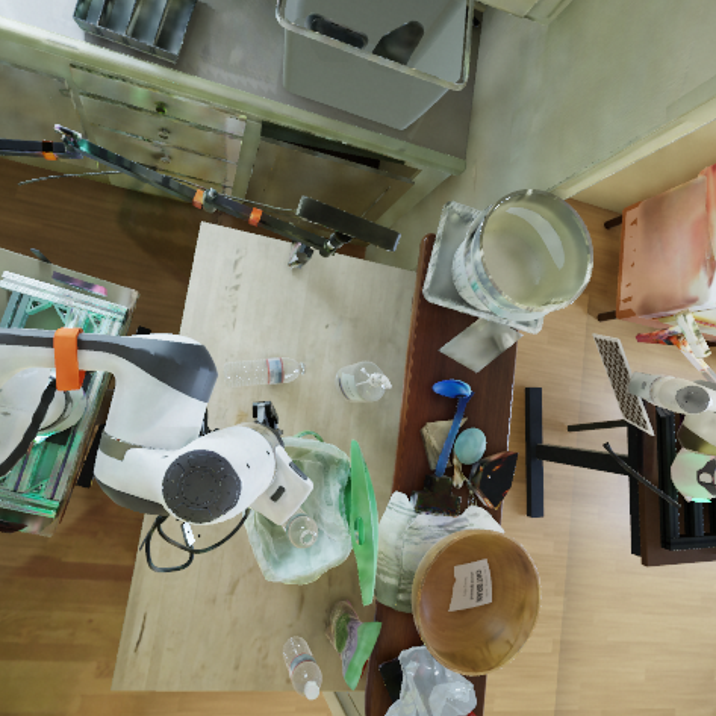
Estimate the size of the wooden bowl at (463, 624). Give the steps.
True size ≈ 28.7 cm
Edges: (476, 528), (476, 674)
Apparent size = 674 − 528 = 146 px
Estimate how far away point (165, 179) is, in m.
0.89
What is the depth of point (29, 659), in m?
1.82
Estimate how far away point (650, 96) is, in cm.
85.5
